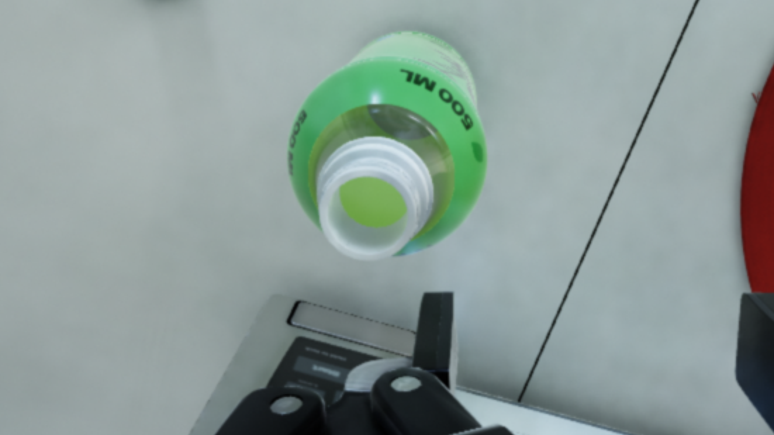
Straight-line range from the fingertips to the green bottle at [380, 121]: 8.5cm.
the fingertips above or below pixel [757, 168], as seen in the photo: Below.
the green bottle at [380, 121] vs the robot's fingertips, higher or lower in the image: Higher.
